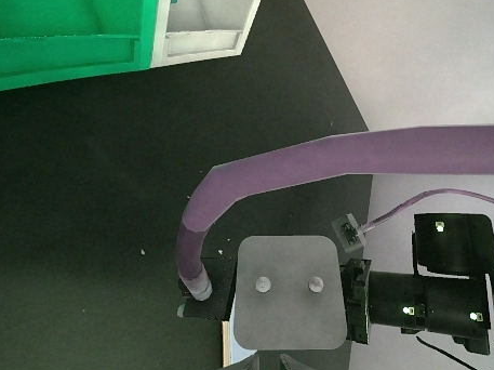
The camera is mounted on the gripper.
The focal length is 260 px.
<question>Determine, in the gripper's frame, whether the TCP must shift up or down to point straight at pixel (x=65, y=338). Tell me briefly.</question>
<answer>Move up.</answer>
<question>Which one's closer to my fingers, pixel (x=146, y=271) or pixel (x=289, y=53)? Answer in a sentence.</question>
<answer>Comparing pixel (x=146, y=271) with pixel (x=289, y=53), the fingertips are nearer to pixel (x=146, y=271).</answer>
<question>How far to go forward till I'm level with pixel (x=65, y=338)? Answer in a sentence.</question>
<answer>Along the gripper's pointing direction, pixel (x=65, y=338) lies ahead of the fingertips by 0.7 centimeters.</answer>
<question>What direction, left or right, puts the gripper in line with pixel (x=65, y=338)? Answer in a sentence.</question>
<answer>For alignment with pixel (x=65, y=338), the direction of travel is left.</answer>
